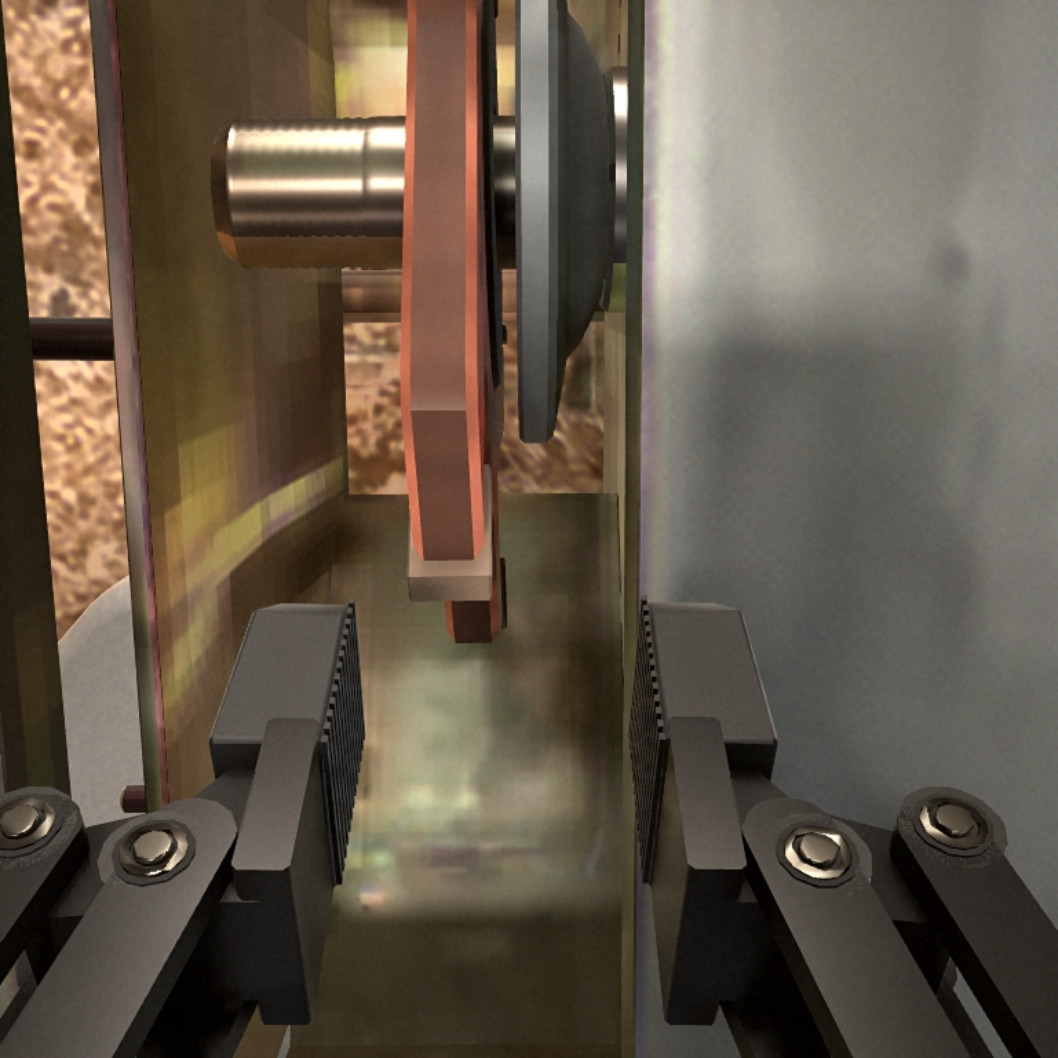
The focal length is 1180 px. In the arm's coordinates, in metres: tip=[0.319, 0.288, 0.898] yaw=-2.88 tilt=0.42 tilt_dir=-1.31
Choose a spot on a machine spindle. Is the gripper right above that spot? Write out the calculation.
Machine spindle: pixel (314, 215)
Where the gripper would land: (526, 338)
Offset right in the picture ~ -0.031 m
Offset up in the picture ~ 0.046 m
Picture right, in the arm's axes = (cos(yaw), sin(yaw)) = (cos(-2.88), sin(-2.88)) = (-0.966, -0.259)
Picture up, in the arm's axes = (-sin(yaw), cos(yaw)) = (0.259, -0.966)
Move = offset right * picture right + offset up * picture up = -0.031 * (-0.966, -0.259) + 0.046 * (0.259, -0.966) = (0.042, -0.036) m
Target = tip + move = (0.319, 0.288) + (0.042, -0.036) = (0.361, 0.252) m
Length of the move = sqrt(0.042**2 + (-0.036)**2) = 0.055 m
Lined up (within 0.02 m)? 0.055 >= 0.02, so no
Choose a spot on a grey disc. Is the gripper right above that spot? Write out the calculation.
Grey disc: pixel (544, 310)
Where the gripper would land: (526, 338)
Offset right in the picture ~ 0.005 m
Offset up in the picture ~ 0.031 m
Picture right, in the arm's axes = (cos(yaw), sin(yaw)) = (cos(-2.88), sin(-2.88)) = (-0.966, -0.259)
Picture up, in the arm's axes = (-sin(yaw), cos(yaw)) = (0.259, -0.966)
Move = offset right * picture right + offset up * picture up = 0.005 * (-0.966, -0.259) + 0.031 * (0.259, -0.966) = (0.003, -0.031) m
Target = tip + move = (0.319, 0.288) + (0.003, -0.031) = (0.322, 0.257) m
Length of the move = sqrt(0.003**2 + (-0.031)**2) = 0.031 m
Lined up (within 0.02 m)? 0.031 >= 0.02, so no
